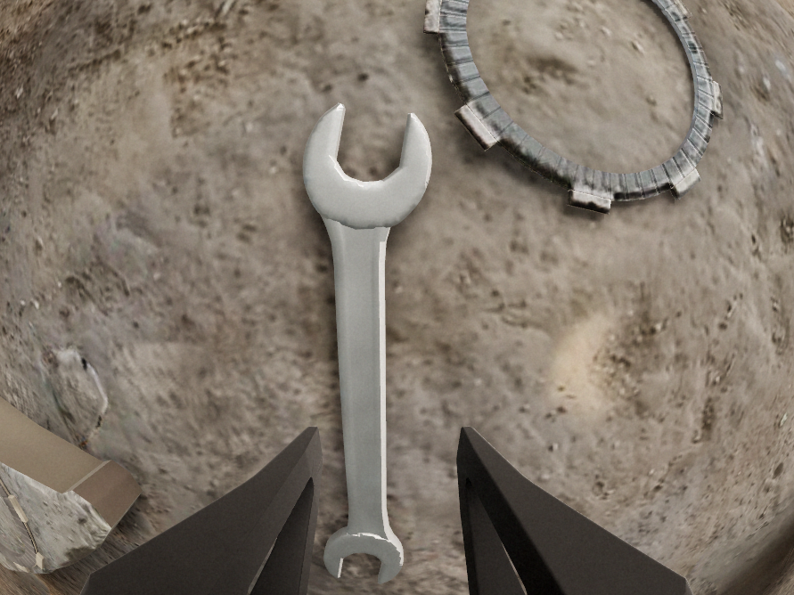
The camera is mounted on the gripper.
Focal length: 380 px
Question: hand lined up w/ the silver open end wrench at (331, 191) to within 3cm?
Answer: no

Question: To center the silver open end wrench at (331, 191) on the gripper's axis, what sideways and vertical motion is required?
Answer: left: 2cm, up: 6cm

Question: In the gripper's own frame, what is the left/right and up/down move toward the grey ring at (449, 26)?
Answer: right: 2cm, up: 12cm

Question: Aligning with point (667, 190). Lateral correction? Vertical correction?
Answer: right: 10cm, up: 8cm

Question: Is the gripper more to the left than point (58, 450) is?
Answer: no

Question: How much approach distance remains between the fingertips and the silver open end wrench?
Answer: 4cm

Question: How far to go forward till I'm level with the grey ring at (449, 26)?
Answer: 6cm

